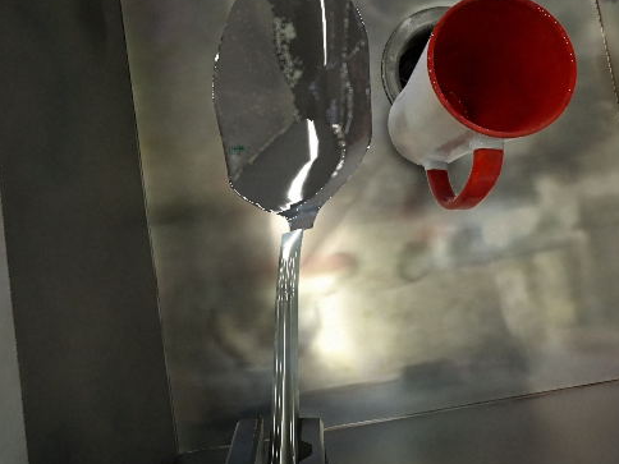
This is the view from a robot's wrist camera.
Depth estimate for the metal spoon at pixel (299, 9), please. In cm, please. Reply in plain English.
Somewhere near 10.4 centimeters.

Work out how far the surface at (567, 223) is from the metal spoon at pixel (299, 9). In cm, please. Reply in plain English.
Just about 31.5 centimeters.

Is it more than 60 centimeters from the camera to the surface at (389, 38)? Write 1 for yes and 0 for no.
0

Checking: how far is the surface at (118, 462) from my camera right now (cm)? Reply in plain English.
Close to 22.1 centimeters.

